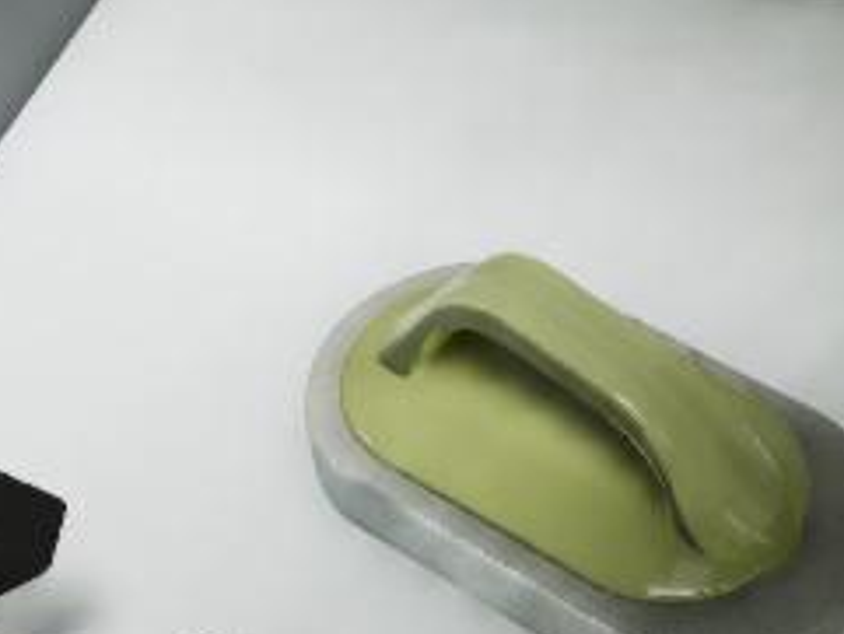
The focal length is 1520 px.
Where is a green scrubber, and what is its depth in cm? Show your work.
Position in the image: (656, 562)
Opposite edges: (511, 621), (668, 333)
Size in the image = √((668 - 511)² + (621 - 333)²) = 328 px
True size ≈ 7.2 cm
Distance from the camera = focal length · true size / size in the image = 1520 · 7.2 / 328 = 33.4 cm
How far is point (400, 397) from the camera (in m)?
0.342
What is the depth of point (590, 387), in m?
0.311
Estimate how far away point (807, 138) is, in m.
0.451
